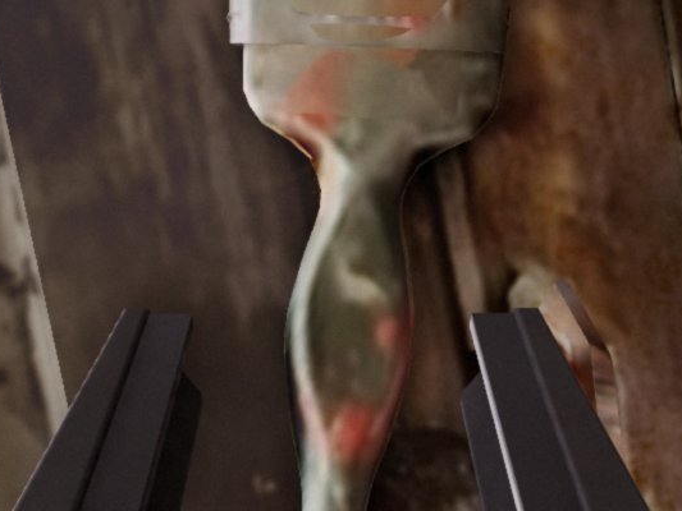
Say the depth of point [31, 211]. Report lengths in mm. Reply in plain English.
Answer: About 154 mm.
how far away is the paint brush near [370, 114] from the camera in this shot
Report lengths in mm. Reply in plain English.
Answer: The depth is 139 mm.
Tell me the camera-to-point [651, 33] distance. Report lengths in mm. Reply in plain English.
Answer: Somewhere near 153 mm.
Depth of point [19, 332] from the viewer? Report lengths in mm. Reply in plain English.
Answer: Close to 162 mm.
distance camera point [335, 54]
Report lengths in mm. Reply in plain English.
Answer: 137 mm or so.
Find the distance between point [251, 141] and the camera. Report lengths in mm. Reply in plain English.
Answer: Close to 153 mm.
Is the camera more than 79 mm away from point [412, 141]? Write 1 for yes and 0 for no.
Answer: 1
